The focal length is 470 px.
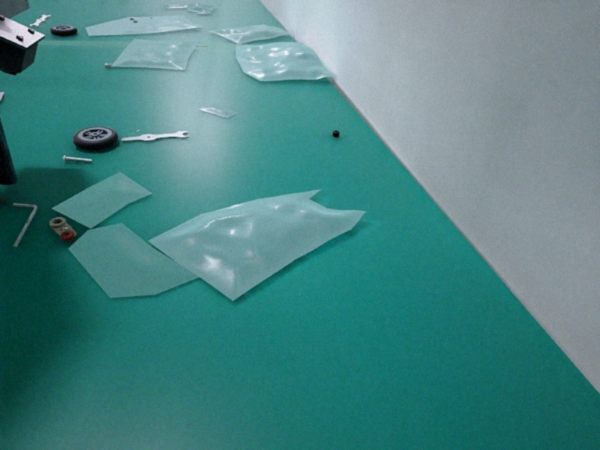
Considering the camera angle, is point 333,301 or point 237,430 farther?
point 333,301

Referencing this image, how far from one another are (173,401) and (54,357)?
0.07 m

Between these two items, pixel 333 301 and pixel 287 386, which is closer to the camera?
pixel 287 386

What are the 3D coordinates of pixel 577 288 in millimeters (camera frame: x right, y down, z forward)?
(142, 33, 242)

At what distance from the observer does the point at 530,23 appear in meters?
0.26

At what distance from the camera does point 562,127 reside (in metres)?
0.24

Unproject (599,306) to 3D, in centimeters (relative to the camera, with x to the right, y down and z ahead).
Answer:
(14.6, 4.0, 23.0)

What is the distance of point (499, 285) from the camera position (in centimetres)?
29.6

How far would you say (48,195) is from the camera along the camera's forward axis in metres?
0.34

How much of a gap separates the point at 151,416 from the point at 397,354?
0.403ft

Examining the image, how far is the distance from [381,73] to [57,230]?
0.31m

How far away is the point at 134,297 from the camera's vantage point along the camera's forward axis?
265mm

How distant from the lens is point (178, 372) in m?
0.23

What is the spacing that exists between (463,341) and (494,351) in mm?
16

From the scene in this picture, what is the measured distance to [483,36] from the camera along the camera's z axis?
0.980 ft

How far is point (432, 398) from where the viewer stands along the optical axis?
225mm

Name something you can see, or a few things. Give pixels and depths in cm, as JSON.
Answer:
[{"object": "loose black wheel", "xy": [102, 140], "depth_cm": 40.1}, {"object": "translucent plastic sheet", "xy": [130, 269], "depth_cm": 28.0}, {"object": "clear plastic sheet", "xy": [123, 23], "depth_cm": 75.7}, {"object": "clear plastic bag", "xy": [238, 235], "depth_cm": 30.4}]

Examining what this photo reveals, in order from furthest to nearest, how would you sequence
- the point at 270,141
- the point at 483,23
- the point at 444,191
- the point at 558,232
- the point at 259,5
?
the point at 259,5 > the point at 270,141 > the point at 444,191 > the point at 483,23 > the point at 558,232
